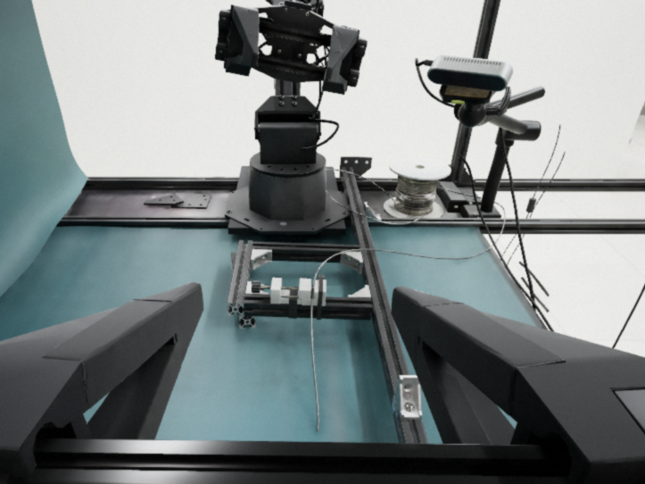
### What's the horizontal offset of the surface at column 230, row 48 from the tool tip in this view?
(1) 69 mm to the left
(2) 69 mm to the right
(1)

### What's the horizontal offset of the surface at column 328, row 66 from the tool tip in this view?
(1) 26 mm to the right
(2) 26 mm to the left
(1)

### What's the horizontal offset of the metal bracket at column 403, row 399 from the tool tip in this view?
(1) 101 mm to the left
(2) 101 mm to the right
(2)

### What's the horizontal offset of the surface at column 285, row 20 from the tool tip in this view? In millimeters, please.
16 mm to the left

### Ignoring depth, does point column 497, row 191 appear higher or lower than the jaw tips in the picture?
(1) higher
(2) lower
(1)

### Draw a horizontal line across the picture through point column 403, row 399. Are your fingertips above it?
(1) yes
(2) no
(1)

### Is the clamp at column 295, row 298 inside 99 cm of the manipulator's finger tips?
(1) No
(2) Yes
(2)

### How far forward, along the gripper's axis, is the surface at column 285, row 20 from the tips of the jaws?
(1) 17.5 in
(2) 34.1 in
(1)

